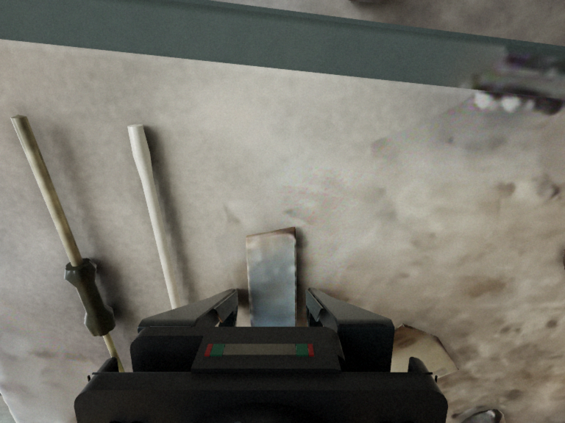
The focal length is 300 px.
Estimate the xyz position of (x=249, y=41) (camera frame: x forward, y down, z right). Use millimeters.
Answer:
(128, -73, -14)

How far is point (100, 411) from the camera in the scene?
0.270 feet

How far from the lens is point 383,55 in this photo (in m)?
0.131

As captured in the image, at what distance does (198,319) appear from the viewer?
0.111 m

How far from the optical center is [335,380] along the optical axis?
84 mm

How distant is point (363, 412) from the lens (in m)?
0.082

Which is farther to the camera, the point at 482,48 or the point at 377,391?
the point at 482,48

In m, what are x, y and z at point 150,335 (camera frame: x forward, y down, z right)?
(0.100, 0.041, -0.044)

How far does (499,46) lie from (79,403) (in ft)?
0.655

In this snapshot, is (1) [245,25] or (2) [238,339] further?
(1) [245,25]

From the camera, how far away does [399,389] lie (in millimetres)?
81

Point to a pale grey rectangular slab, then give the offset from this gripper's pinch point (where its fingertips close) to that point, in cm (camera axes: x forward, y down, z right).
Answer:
(273, 302), offset (-0.2, 0.1, 0.0)

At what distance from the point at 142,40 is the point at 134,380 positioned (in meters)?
0.129

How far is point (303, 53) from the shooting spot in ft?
0.428

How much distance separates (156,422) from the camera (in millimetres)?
83
